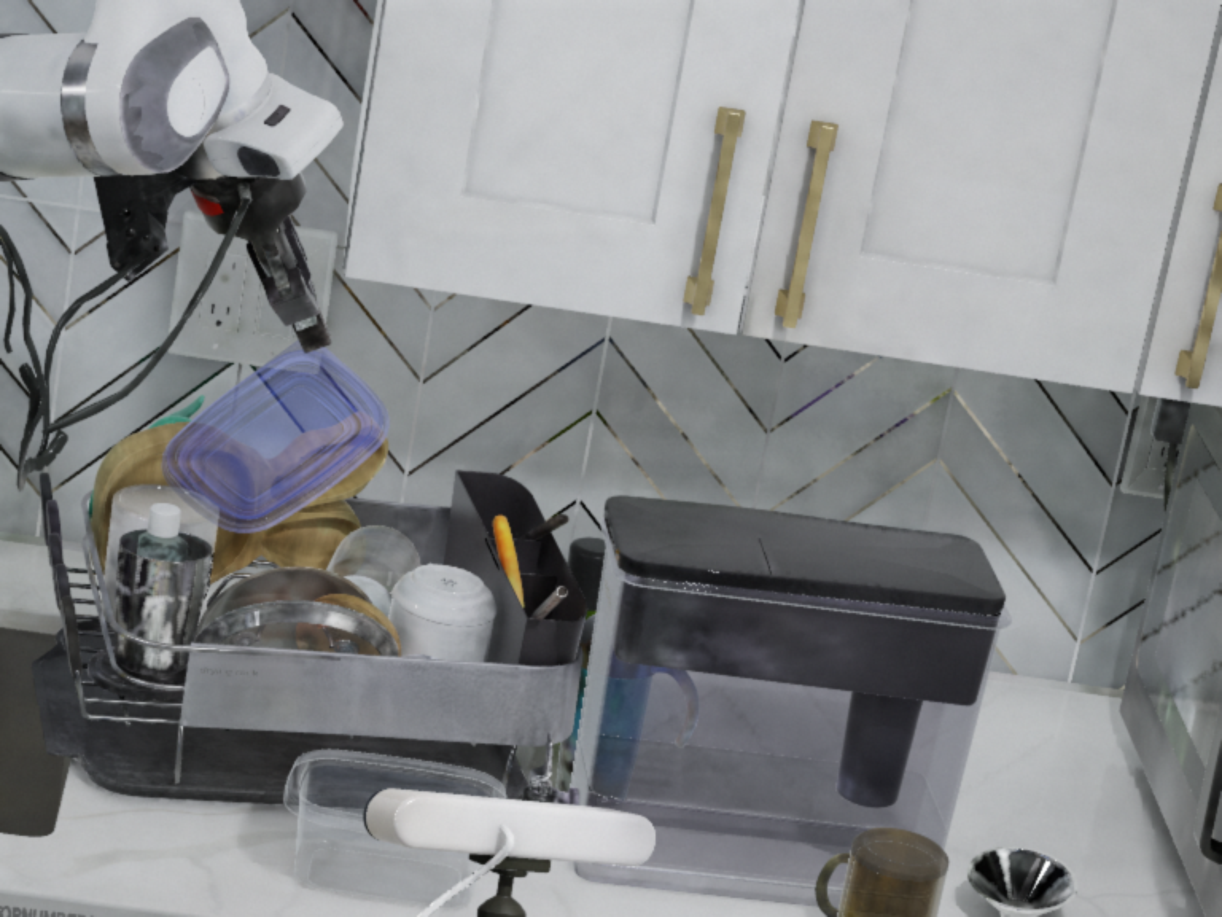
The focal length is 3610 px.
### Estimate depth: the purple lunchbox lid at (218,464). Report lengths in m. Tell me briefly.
Close to 2.67 meters.

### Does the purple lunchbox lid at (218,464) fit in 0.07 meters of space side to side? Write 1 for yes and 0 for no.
0

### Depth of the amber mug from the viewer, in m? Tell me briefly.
Roughly 2.54 meters from the viewpoint.

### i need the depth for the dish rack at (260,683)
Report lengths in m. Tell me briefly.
Maybe 2.61 meters.

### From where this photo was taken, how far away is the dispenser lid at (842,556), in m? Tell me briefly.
It's about 2.60 meters away.

